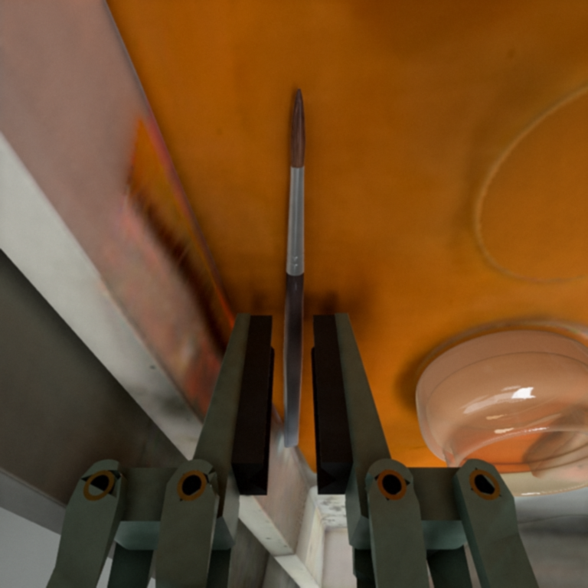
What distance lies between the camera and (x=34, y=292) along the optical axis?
79 mm

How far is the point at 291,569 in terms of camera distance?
251 millimetres

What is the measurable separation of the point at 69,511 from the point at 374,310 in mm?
108

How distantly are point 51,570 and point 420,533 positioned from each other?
1.632 meters

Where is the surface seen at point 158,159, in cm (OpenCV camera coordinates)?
(-3.7, -3.7, 9.4)

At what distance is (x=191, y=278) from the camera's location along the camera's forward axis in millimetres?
109

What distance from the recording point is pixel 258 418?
0.089 m

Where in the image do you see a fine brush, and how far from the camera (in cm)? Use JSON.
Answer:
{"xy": [292, 298], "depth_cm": 12.4}

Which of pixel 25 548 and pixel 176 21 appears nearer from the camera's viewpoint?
pixel 176 21

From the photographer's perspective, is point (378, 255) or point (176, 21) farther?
point (378, 255)

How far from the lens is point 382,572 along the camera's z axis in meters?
0.062

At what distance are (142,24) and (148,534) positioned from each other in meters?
0.117

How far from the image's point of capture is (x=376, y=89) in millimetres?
85

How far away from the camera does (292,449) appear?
0.733 feet

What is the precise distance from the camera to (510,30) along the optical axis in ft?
0.250

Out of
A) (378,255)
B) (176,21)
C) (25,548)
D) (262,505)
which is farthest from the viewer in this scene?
(25,548)

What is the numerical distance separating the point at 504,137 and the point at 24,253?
0.386ft

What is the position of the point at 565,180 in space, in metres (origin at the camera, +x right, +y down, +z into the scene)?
(0.077, -0.032, 0.097)
